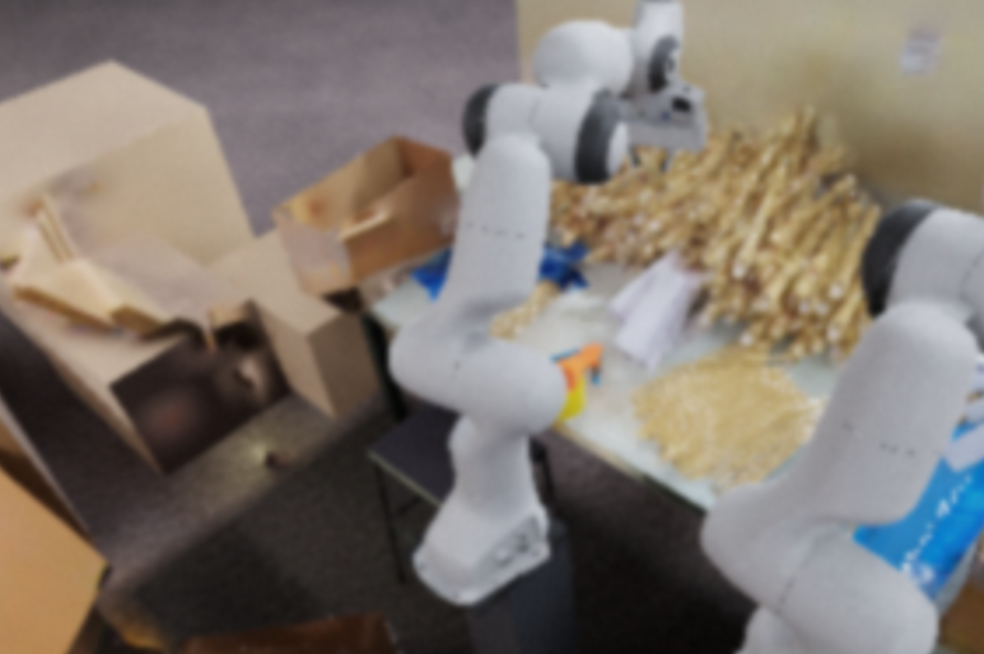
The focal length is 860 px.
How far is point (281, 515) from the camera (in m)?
2.253
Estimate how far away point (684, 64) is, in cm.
190.4
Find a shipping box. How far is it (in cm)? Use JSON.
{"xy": [337, 232], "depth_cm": 167.0}
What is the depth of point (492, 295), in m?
1.054
